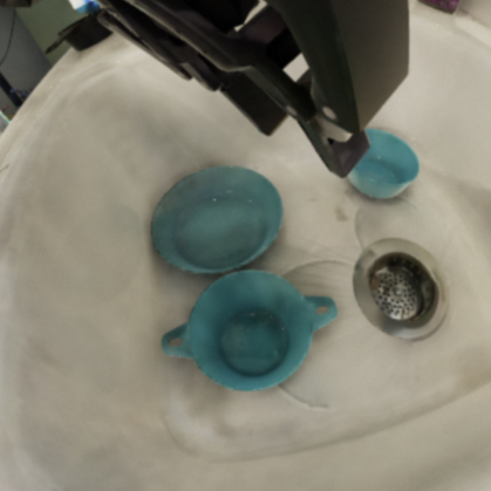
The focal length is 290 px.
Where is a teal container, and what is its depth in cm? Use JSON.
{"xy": [275, 327], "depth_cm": 26.5}
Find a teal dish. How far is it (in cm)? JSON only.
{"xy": [220, 204], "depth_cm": 34.6}
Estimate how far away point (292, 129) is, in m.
0.31
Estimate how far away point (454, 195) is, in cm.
25.5
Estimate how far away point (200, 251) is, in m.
0.32
